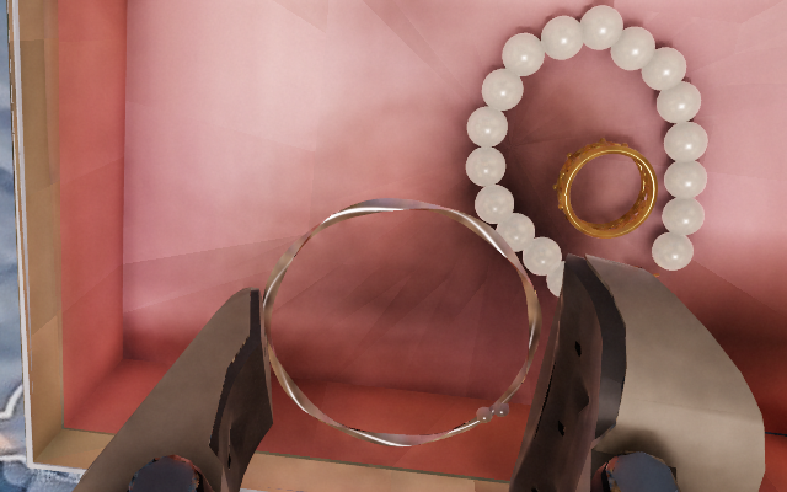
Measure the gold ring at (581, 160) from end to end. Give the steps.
True span ≈ 2.4 cm
Edges: (559, 210), (653, 168)
Span in the image = √((653 - 559)² + (210 - 168)²) = 103 px
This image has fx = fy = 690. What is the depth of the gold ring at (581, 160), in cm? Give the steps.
Depth = focal length × true span / span in the image = 690 × 2.4 / 103 = 16.1 cm
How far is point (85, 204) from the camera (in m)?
0.159
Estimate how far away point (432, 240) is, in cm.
18.4
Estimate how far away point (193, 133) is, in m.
0.177
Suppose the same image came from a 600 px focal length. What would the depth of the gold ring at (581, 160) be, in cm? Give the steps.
Depth = focal length × true span / span in the image = 600 × 2.4 / 103 = 14.0 cm
